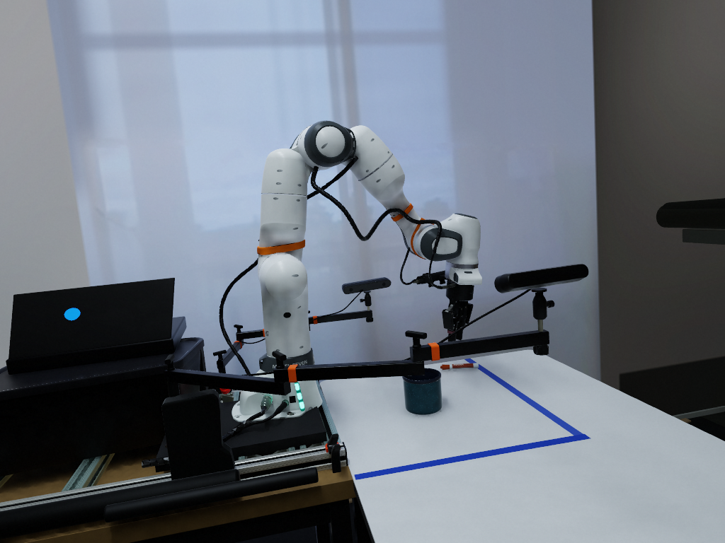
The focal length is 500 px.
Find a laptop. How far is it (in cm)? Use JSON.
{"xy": [37, 345], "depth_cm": 115.7}
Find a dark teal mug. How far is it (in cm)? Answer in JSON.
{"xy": [425, 403], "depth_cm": 125.8}
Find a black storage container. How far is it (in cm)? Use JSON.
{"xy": [183, 351], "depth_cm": 123.5}
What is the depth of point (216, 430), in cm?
96.4
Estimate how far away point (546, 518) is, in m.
0.83
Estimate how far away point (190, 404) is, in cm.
94.8
